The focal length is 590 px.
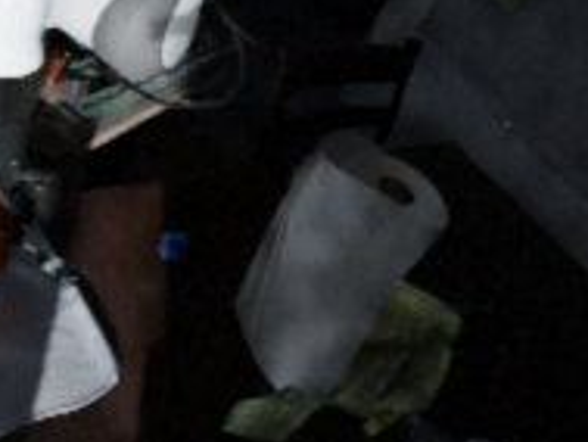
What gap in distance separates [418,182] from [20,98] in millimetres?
422

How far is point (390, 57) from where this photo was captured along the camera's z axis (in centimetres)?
128.7

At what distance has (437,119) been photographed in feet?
5.127

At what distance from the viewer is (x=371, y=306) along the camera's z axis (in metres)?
0.661

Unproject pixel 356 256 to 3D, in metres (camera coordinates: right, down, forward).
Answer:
(0.061, 0.040, 0.619)

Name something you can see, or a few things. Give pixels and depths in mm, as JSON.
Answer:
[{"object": "white paper towel roll", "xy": [318, 281], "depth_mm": 644}, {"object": "large white cloth", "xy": [51, 334], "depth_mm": 659}]

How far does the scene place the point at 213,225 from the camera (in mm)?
919

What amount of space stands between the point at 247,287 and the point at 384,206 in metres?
0.279

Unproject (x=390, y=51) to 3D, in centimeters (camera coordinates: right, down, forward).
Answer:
(19.1, -34.6, 128.0)

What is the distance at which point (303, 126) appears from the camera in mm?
1186

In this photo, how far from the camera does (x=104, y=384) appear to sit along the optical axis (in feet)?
2.111

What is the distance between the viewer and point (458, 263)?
1.143 meters

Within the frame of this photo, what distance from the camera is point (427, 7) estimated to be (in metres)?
1.532
